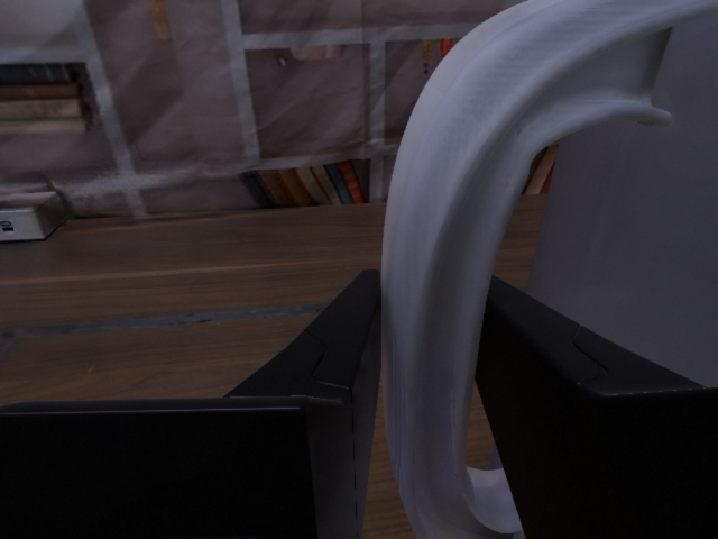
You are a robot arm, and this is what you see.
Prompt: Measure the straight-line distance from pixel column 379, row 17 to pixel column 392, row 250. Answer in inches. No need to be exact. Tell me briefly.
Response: It's about 23 inches.

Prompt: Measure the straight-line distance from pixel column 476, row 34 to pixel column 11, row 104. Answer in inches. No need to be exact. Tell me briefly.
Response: It's about 27 inches.

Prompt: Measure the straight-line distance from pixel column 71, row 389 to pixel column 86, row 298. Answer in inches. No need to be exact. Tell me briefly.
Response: It's about 6 inches.

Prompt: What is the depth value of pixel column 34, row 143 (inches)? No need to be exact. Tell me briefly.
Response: Pixel column 34, row 143 sits about 24 inches away.

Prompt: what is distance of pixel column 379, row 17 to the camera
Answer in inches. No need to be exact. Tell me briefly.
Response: Looks like 23 inches.

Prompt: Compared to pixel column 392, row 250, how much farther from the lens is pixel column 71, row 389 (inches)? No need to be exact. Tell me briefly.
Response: Close to 13 inches.

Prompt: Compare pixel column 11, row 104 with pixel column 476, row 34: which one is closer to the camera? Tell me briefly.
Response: Pretty sure it's pixel column 476, row 34.

